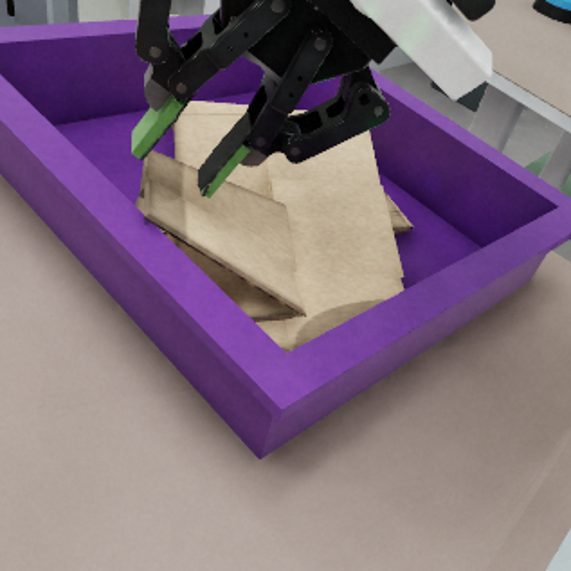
the tub at (81, 87) or point (568, 15) farther away	Point (568, 15)
camera depth of point (407, 188)	51.8 centimetres
point (121, 229) range from camera	31.0 centimetres
camera range to point (283, 224)	40.5 centimetres
measured depth of point (570, 330)	43.2 centimetres
point (562, 4) depth beyond point (240, 154)	73.6 centimetres
